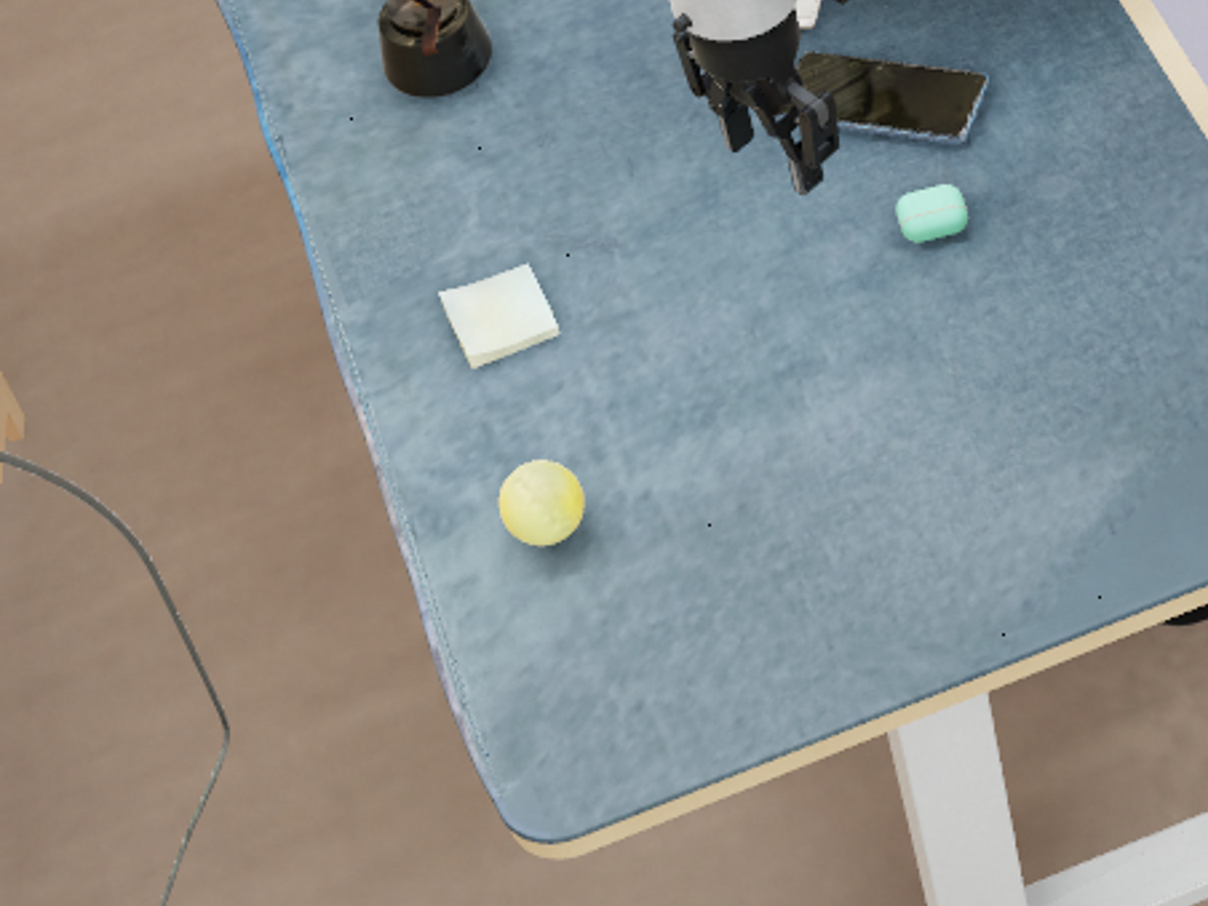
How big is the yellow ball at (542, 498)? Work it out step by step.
Physical span ≈ 6.2 cm
Edges: (542, 459), (542, 544)
Span in the image = 544 - 459 = 85 px
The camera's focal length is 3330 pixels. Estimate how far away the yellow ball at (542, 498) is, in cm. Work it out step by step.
Distance from the camera = focal length · physical span / span in the image = 3330 · 6.2 / 85 = 242.9 cm
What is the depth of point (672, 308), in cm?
259.6
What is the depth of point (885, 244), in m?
2.608
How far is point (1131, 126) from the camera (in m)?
2.652
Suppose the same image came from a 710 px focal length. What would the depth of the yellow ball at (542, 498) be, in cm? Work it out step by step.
Distance from the camera = focal length · physical span / span in the image = 710 · 6.2 / 85 = 51.8 cm
